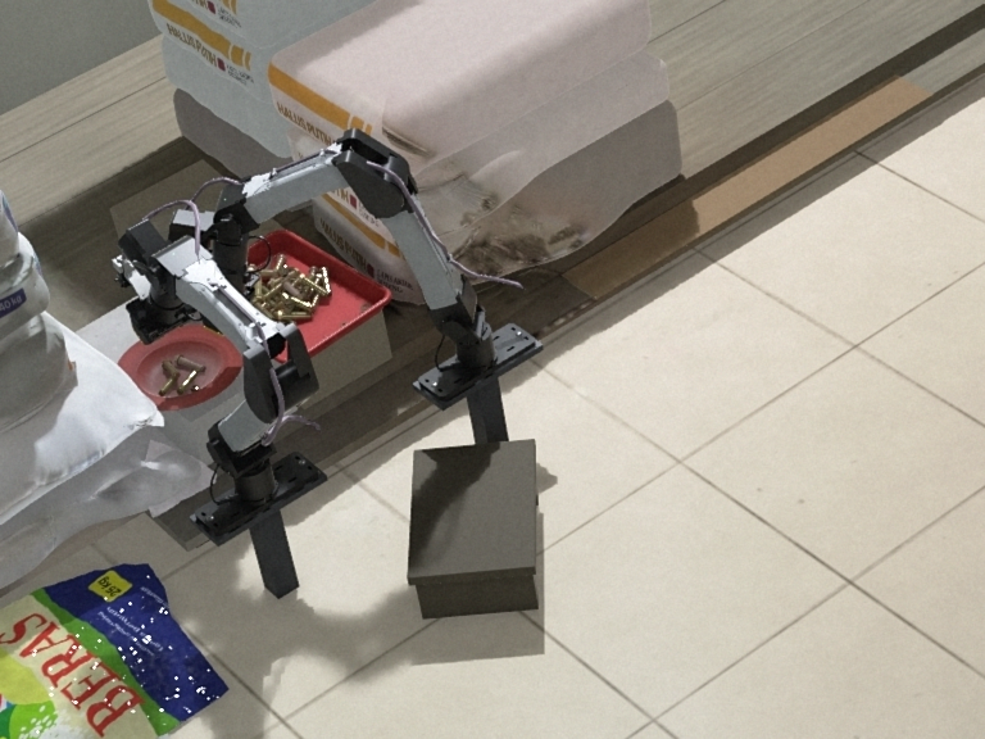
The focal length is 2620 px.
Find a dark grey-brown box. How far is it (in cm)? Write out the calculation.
Position in the image: (449, 562)
Opposite edges: (409, 529), (535, 529)
Apparent size = 535 − 409 = 126 px
True size ≈ 20.2 cm
Distance from the camera = focal length × true size / apparent size = 2620 × 20.2 / 126 = 420.0 cm
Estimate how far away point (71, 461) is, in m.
4.16
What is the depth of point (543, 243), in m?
4.60
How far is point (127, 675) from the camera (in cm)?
409.8
